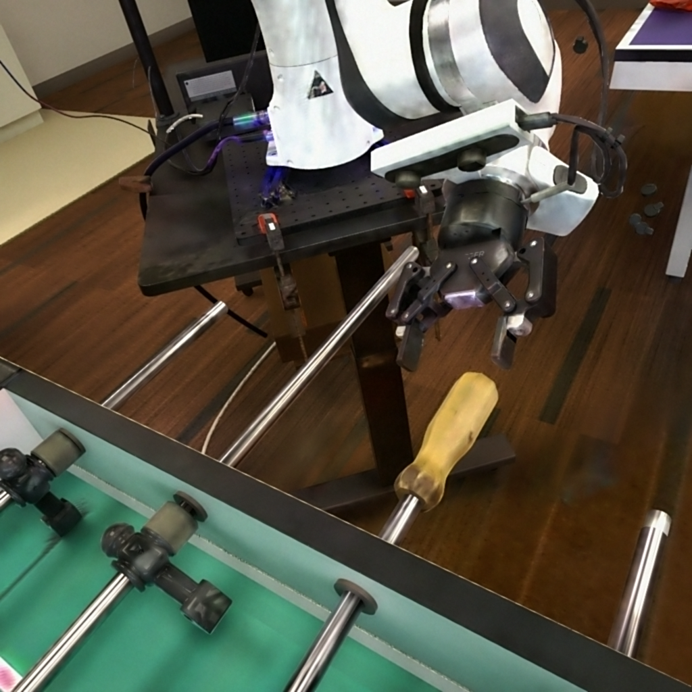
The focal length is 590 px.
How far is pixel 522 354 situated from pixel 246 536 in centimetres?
138.4

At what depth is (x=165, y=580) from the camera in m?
0.408

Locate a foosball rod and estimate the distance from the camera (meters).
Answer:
[641,567], 0.355 meters

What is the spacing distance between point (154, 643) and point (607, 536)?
1065 mm

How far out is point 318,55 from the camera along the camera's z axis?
786 millimetres

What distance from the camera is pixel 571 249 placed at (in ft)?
6.638

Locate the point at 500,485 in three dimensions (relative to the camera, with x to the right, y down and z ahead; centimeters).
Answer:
(35.9, 32.5, 136.9)

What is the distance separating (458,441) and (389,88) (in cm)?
31.4

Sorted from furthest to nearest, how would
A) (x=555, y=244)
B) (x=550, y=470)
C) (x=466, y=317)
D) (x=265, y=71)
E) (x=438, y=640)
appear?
(x=555, y=244) > (x=466, y=317) > (x=550, y=470) > (x=265, y=71) > (x=438, y=640)

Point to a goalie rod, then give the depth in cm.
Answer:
(21, 477), 47.6 cm

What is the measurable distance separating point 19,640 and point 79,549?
0.264 ft

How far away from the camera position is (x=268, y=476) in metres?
1.494

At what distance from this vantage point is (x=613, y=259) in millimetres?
1944

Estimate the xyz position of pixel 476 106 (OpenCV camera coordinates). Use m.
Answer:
(0.115, -0.212, 0.520)

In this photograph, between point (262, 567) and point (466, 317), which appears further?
point (466, 317)

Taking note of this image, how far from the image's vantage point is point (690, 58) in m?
1.173

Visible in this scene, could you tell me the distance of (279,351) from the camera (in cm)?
145.9

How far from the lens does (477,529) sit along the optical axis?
4.250ft

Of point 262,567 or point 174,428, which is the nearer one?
point 262,567
